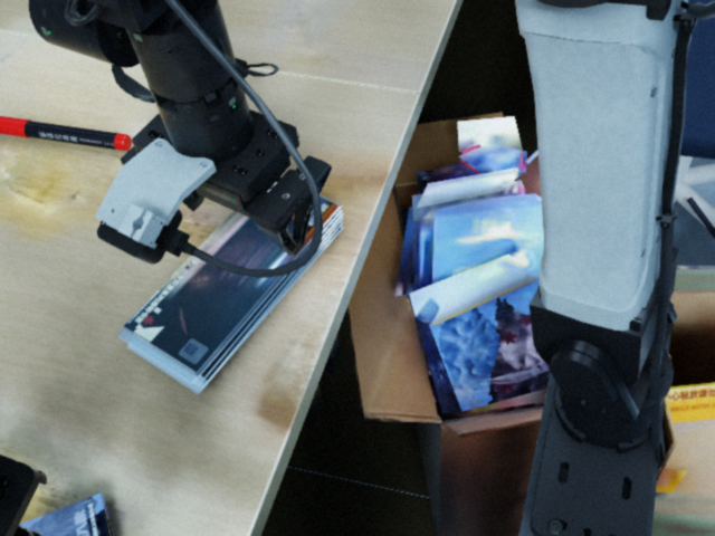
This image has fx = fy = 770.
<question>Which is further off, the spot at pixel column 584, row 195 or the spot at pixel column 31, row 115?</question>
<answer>The spot at pixel column 31, row 115</answer>
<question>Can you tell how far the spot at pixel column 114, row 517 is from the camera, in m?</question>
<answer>About 0.540m</answer>
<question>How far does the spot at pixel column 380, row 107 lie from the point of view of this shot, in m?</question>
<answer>About 0.765m</answer>
